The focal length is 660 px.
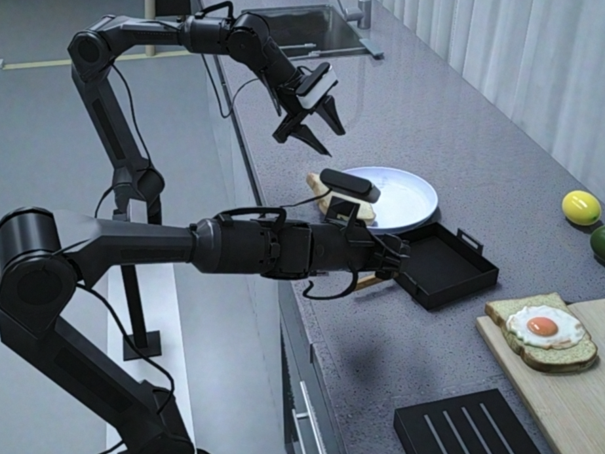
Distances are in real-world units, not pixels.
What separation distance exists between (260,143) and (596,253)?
0.728 m

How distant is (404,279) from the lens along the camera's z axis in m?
1.022

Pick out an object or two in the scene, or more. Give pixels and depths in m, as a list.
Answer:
- fried egg [533, 331]: 0.883 m
- bread slice [543, 359]: 0.854 m

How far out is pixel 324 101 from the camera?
3.615 ft

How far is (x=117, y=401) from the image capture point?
2.305ft

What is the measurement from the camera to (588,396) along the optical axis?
82.2cm

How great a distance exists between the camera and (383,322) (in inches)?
38.10

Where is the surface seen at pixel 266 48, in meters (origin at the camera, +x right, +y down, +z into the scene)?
(-0.056, -0.276, 1.028)

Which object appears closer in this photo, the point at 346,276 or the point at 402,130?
the point at 346,276

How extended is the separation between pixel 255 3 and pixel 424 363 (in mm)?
1872

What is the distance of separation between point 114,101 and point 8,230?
0.616 m

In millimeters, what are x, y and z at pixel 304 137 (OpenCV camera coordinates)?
(3, -147, 1088)

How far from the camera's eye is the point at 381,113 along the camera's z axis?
5.249 feet

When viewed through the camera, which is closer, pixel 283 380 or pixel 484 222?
pixel 484 222

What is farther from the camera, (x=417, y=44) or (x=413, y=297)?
(x=417, y=44)

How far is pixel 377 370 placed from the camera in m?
0.887

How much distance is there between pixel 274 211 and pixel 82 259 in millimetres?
196

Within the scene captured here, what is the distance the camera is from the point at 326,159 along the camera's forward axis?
55.19 inches
